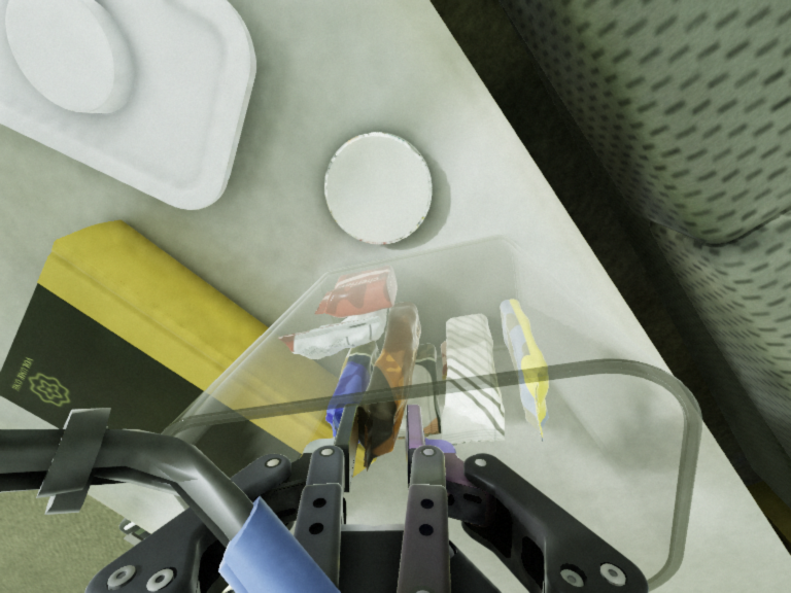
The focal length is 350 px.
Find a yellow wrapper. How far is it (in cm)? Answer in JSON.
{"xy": [537, 398], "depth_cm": 16.2}
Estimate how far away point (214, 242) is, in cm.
24.1
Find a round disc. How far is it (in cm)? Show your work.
Location: (362, 178)
Edge pixels: (377, 131), (377, 243)
Apparent span = 243 − 131 = 112 px
Actual span ≈ 6.4 cm
Distance = focal length × actual span ÷ apparent span = 350 × 6.4 ÷ 112 = 20.0 cm
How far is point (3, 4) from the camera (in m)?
0.166
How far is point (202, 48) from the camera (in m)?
0.166
